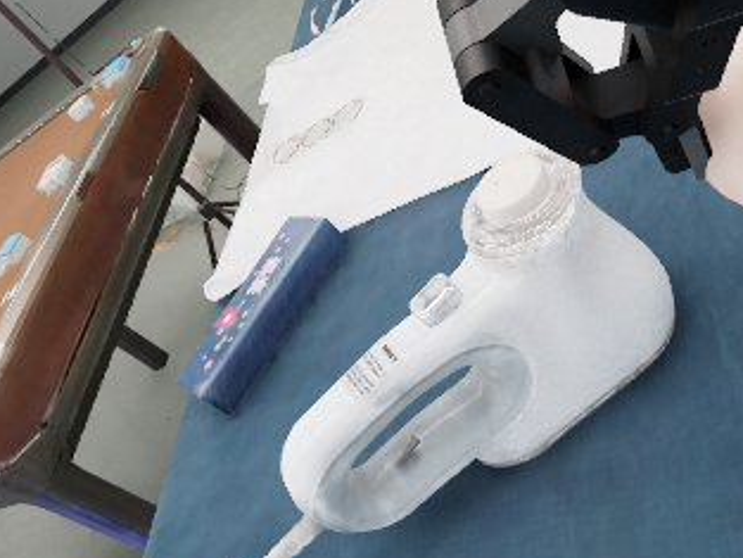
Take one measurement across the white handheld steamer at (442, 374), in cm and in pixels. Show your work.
Physical size ≈ 18.1 cm
Edges: (294, 500), (619, 225)
Size in the image = √((619 − 294)² + (500 − 225)²) = 426 px
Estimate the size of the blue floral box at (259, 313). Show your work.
Physical size ≈ 15.8 cm
Edges: (201, 400), (325, 218)
Size in the image = √((325 − 201)² + (400 − 218)²) = 220 px
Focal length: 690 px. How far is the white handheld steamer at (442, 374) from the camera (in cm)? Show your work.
Distance = focal length × physical size ÷ size in the image = 690 × 18.1 ÷ 426 = 29.3 cm
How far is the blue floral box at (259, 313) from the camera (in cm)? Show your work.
Distance = focal length × physical size ÷ size in the image = 690 × 15.8 ÷ 220 = 49.6 cm
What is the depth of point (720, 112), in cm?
19.2
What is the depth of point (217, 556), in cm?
42.9
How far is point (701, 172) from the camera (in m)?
0.209
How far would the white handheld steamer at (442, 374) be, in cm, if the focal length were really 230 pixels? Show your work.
Distance = focal length × physical size ÷ size in the image = 230 × 18.1 ÷ 426 = 9.8 cm
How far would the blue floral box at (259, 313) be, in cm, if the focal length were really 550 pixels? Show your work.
Distance = focal length × physical size ÷ size in the image = 550 × 15.8 ÷ 220 = 39.5 cm
